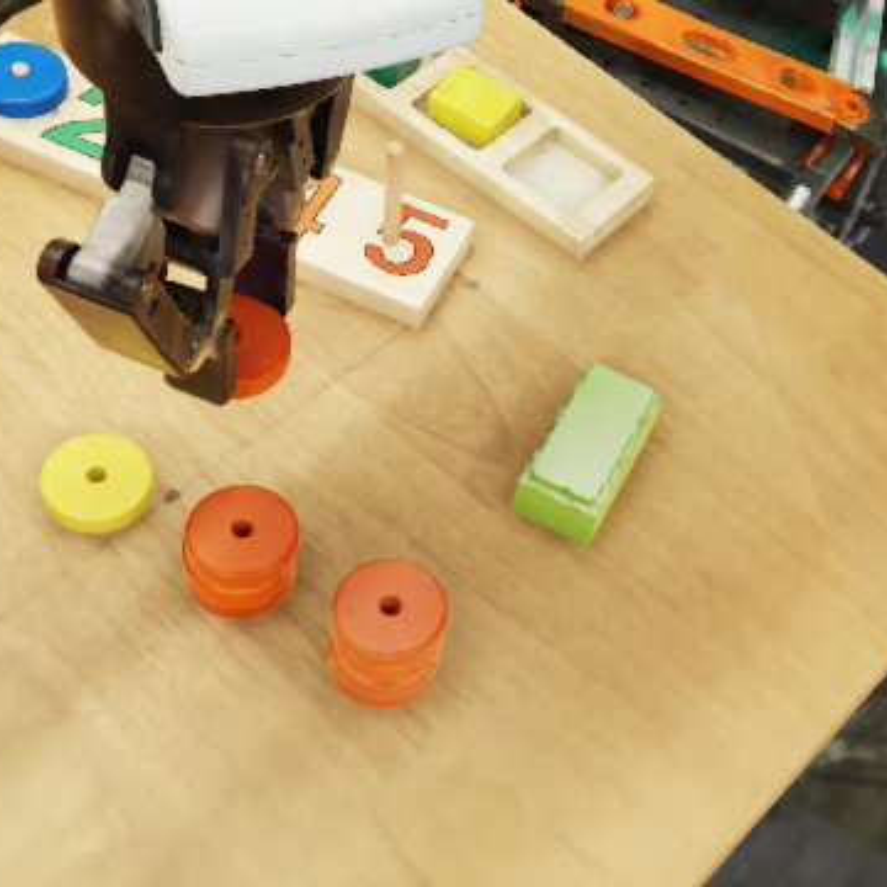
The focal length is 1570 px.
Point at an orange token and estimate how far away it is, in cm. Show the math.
Pixel: (412, 634)
Opposite edges: (330, 614), (448, 614)
Apparent size = 448 - 330 = 118 px
True size ~ 3.7 cm
Distance = focal length * true size / apparent size = 1570 * 3.7 / 118 = 49.2 cm
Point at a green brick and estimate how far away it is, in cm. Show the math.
Pixel: (595, 474)
Opposite edges: (547, 524), (627, 377)
Apparent size = sqrt((627 - 547)**2 + (524 - 377)**2) = 167 px
True size ~ 6.5 cm
Distance = focal length * true size / apparent size = 1570 * 6.5 / 167 = 61.1 cm
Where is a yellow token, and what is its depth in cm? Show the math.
Pixel: (104, 498)
Opposite edges: (40, 482), (152, 482)
Apparent size = 152 - 40 = 112 px
True size ~ 3.7 cm
Distance = focal length * true size / apparent size = 1570 * 3.7 / 112 = 51.9 cm
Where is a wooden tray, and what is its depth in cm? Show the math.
Pixel: (575, 181)
Opposite edges: (410, 76), (620, 224)
Apparent size = sqrt((620 - 410)**2 + (224 - 76)**2) = 257 px
True size ~ 11.5 cm
Distance = focal length * true size / apparent size = 1570 * 11.5 / 257 = 70.3 cm
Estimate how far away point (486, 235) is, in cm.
65.9
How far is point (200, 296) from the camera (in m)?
0.44
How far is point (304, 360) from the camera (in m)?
0.60
